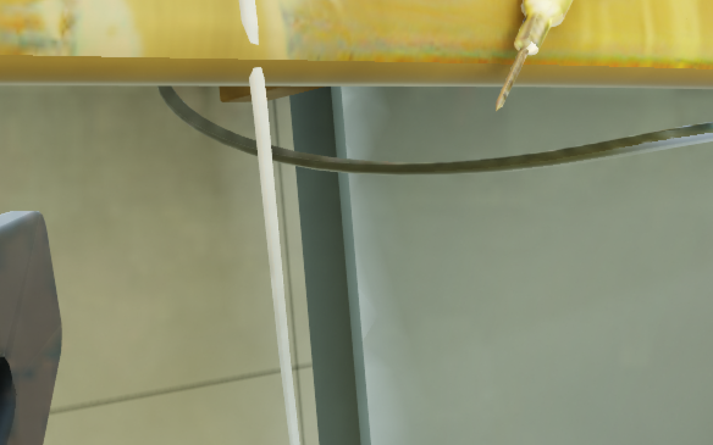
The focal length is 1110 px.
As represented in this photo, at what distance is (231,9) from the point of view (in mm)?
178

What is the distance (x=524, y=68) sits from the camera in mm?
221

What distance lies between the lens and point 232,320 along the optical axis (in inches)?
40.34

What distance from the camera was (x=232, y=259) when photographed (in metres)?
1.027

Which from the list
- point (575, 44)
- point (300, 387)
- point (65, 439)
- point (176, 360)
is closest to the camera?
point (575, 44)

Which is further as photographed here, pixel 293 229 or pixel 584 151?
pixel 293 229

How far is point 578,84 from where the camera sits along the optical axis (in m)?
0.239

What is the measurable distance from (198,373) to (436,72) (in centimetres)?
82.5

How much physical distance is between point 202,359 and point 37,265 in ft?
3.033

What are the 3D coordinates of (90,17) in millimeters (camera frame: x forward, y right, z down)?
(165, -39, -31)

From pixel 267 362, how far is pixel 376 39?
2.851ft

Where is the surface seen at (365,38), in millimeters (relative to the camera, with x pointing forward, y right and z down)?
(195, 2, -32)

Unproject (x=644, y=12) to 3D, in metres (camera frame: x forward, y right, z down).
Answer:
(0.236, 0.061, -0.045)

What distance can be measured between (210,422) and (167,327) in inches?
3.86

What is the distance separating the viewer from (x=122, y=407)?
95.9cm

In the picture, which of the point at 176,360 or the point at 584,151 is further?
the point at 176,360

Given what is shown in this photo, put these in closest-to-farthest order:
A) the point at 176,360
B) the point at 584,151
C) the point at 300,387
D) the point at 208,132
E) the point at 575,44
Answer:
the point at 575,44
the point at 584,151
the point at 208,132
the point at 176,360
the point at 300,387

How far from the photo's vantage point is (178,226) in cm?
99.7

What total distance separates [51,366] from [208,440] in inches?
36.64

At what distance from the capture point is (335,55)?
0.192m

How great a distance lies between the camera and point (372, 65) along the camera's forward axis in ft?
0.652

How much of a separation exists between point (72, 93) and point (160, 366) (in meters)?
0.251

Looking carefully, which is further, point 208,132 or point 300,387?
point 300,387
